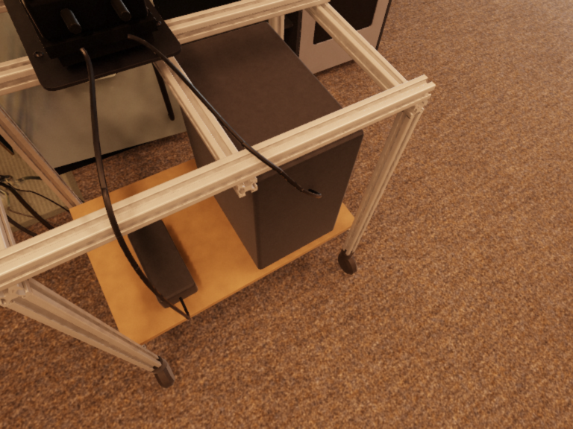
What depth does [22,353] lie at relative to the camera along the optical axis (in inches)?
28.75

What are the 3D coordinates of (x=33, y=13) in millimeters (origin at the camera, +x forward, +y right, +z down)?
(310, -198, -158)

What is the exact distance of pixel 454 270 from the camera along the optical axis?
83.8 cm

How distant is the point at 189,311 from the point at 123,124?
1.628 feet

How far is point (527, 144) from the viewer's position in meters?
1.04

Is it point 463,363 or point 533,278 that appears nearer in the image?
point 463,363

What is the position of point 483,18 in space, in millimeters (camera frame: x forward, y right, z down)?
(1340, 741, -734)

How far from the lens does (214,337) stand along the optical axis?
0.75 metres

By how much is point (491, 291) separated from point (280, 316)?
1.585 feet

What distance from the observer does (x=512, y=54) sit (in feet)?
4.08

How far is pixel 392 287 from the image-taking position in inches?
32.01

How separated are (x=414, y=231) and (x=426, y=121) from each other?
1.246ft

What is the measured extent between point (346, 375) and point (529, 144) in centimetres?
85.4

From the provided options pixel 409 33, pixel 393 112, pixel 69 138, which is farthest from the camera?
pixel 409 33

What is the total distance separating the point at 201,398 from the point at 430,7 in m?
1.47

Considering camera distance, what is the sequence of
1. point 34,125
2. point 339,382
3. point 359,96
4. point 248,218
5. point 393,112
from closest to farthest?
point 393,112
point 248,218
point 339,382
point 34,125
point 359,96

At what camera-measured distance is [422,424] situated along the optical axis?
2.241 feet

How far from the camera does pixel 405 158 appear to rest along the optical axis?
1.00 metres

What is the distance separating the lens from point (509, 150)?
3.371 feet

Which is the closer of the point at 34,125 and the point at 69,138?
the point at 34,125

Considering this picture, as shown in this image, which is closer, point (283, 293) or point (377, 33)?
point (283, 293)

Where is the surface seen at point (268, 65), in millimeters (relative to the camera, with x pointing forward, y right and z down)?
(504, -22, -200)

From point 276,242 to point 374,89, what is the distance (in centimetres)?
74.9
